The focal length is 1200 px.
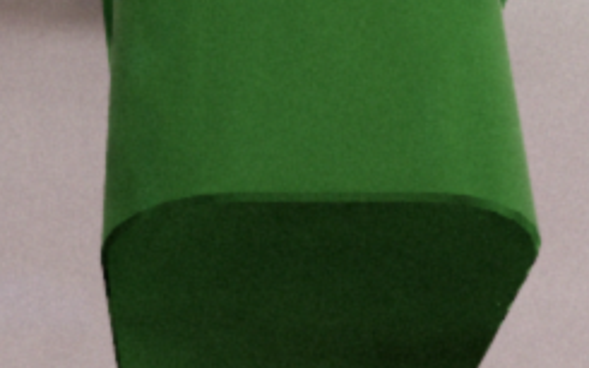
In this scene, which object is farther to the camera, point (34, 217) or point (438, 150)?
point (34, 217)

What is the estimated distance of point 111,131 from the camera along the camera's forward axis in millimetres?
76

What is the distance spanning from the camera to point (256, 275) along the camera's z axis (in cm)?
7.6

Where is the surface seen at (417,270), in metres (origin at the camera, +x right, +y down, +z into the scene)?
(0.008, 0.005, 0.077)

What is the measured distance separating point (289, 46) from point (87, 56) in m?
0.085

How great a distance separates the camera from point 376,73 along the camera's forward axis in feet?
0.238

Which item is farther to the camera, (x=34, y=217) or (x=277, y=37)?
(x=34, y=217)

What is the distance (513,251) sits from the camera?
0.075 metres

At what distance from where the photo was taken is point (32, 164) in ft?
0.577

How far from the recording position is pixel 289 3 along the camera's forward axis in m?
0.075

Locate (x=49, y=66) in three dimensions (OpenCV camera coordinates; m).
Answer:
(-0.032, -0.015, 0.155)

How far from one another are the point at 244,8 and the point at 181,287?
0.018m

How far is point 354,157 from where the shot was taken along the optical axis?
70 millimetres

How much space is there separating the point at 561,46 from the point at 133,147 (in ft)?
0.314

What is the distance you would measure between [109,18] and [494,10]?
0.090ft

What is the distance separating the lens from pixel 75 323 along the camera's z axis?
0.227m

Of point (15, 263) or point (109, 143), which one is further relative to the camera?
point (15, 263)

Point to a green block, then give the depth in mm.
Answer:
(268, 70), 72 mm
